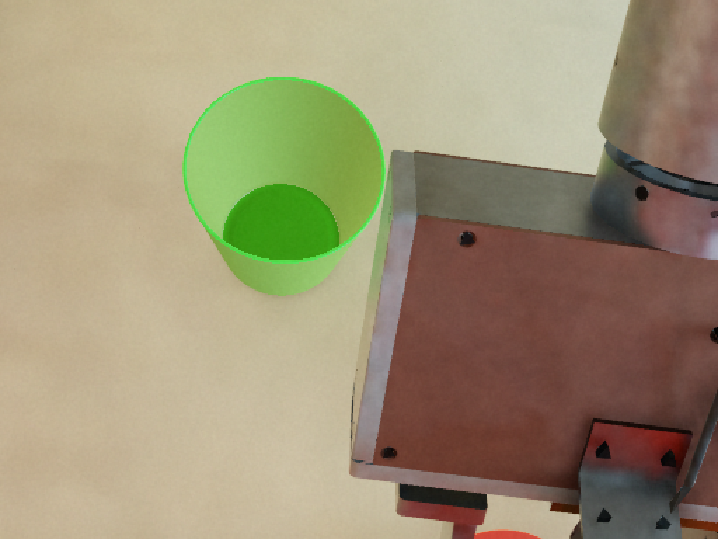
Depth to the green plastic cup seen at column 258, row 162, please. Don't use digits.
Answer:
four hundred fifty-five millimetres
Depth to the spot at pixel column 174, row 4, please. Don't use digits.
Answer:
four hundred ninety-nine millimetres
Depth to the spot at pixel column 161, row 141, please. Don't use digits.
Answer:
four hundred seventy-seven millimetres
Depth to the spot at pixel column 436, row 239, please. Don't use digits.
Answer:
two hundred fifty-four millimetres
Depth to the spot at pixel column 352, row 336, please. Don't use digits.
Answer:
four hundred fifty-seven millimetres
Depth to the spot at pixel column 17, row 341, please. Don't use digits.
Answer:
four hundred forty-three millimetres
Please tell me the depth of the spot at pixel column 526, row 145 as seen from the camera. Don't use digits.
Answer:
four hundred ninety-three millimetres
